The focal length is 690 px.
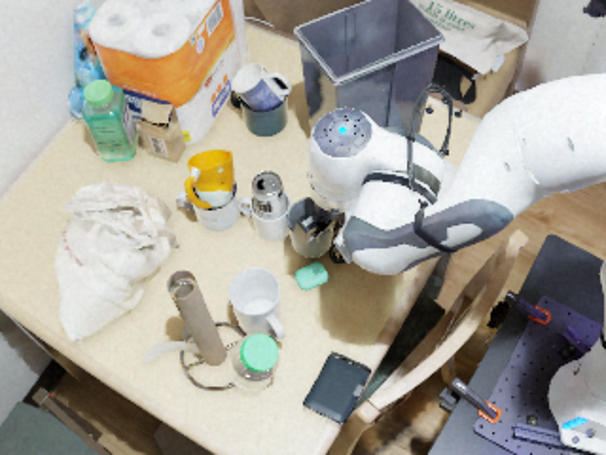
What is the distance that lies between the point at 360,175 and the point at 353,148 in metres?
0.057

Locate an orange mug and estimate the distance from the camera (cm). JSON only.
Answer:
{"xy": [220, 165], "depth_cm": 124.7}

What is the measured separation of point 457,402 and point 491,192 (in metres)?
0.619

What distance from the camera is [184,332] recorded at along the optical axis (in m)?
1.217

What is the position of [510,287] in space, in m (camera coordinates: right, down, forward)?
(0.660, 0.191, 2.117)

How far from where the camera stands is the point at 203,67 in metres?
1.358

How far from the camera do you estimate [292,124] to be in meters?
1.494

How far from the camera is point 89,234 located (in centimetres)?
120.1

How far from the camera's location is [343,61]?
1.273 metres

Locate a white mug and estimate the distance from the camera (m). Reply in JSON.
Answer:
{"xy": [266, 304], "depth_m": 1.276}

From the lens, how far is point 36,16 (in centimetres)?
130.5

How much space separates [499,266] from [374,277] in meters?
0.242

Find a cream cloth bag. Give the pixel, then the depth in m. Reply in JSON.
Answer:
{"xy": [103, 241], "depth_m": 1.220}

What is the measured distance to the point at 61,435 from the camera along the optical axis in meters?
1.491

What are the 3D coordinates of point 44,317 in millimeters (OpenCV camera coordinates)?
(-511, 177, 1285)

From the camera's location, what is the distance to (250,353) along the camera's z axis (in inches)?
41.27
